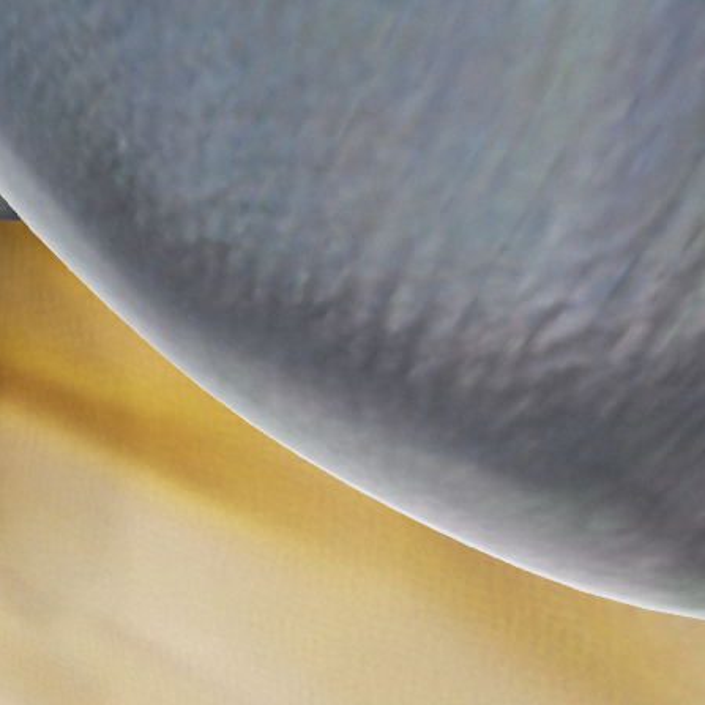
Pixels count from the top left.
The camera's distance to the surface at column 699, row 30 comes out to 8 cm.
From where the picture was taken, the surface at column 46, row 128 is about 12 cm away.
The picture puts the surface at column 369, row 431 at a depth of 11 cm.
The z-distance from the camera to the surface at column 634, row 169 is 8 cm.
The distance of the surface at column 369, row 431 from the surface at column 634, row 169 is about 3 cm.
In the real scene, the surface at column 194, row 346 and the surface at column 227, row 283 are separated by 1 cm, point to point.
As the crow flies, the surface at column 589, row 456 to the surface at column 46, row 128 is 5 cm.
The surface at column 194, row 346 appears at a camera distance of 12 cm.
